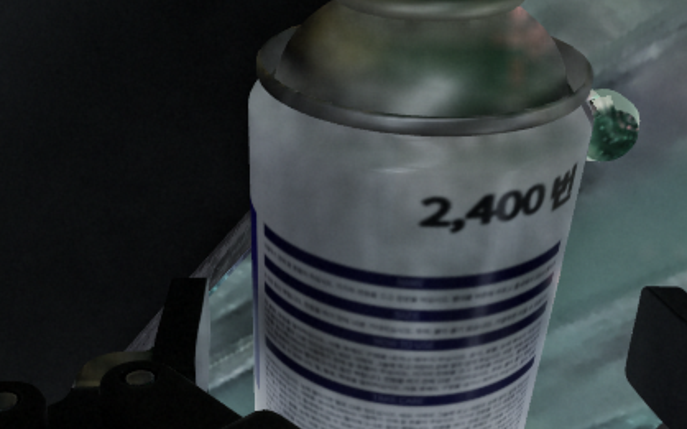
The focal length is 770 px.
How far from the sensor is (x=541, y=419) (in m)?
0.229

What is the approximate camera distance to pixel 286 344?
144 mm

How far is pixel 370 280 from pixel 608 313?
0.354 ft

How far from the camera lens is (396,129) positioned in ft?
0.378

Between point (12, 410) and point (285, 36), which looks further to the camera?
point (285, 36)

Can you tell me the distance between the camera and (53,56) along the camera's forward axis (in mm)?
184

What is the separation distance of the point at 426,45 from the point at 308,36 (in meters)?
0.021

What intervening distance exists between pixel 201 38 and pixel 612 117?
0.309 ft

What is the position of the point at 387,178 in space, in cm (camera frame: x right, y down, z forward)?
(0.6, -0.5, 11.7)

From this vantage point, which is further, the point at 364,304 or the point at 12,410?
the point at 364,304

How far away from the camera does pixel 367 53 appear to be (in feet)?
0.397

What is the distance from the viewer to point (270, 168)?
0.130 metres

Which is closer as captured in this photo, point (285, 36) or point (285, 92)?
point (285, 92)

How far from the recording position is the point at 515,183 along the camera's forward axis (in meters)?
0.121

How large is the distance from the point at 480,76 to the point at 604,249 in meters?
0.098

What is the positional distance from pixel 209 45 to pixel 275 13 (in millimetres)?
18

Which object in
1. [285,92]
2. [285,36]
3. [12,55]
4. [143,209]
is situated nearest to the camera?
[285,92]

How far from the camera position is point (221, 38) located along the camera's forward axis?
0.187 meters

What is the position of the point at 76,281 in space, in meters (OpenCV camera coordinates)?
(-0.077, 0.019, 0.217)

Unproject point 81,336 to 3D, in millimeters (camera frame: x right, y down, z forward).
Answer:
(-79, 37, 226)

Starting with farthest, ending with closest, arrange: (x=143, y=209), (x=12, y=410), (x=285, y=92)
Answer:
(x=143, y=209)
(x=285, y=92)
(x=12, y=410)

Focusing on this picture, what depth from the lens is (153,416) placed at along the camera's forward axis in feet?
0.323

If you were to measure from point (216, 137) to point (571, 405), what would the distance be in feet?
0.413
